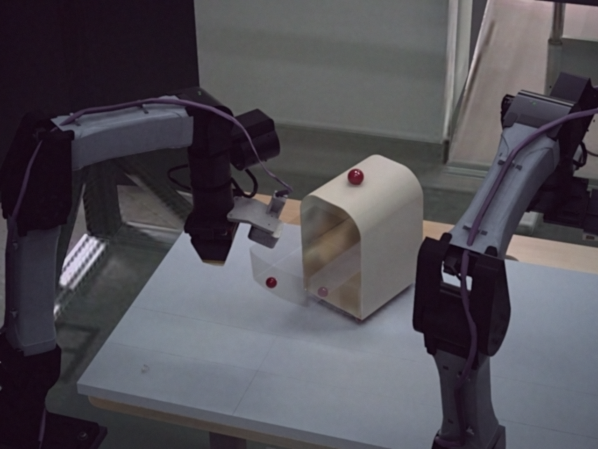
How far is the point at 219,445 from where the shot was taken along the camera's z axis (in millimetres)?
2302

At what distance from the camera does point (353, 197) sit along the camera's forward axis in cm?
193.5

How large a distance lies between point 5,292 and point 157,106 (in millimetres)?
311

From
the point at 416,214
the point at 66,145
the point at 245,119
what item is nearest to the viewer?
the point at 66,145

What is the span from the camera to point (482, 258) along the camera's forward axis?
134.8 centimetres

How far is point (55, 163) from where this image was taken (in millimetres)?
1586

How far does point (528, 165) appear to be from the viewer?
141.6 cm

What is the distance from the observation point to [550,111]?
57.21 inches

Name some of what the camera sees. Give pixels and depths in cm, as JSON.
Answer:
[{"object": "cream dome topped box", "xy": [367, 249], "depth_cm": 194.3}]

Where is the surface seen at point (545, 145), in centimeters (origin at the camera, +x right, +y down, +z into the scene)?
(27.3, -8.7, 142.7)

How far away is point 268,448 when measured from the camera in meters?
2.663

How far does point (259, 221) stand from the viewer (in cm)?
180.0

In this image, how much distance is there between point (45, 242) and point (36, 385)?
21.3 centimetres

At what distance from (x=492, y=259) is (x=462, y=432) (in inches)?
10.23

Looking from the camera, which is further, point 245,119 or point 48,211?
point 245,119

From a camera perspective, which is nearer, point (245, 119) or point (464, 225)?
point (464, 225)

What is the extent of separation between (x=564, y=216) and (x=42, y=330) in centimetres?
69.8

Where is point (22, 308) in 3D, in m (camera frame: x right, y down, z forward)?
(-0.363, 0.110, 1.691)
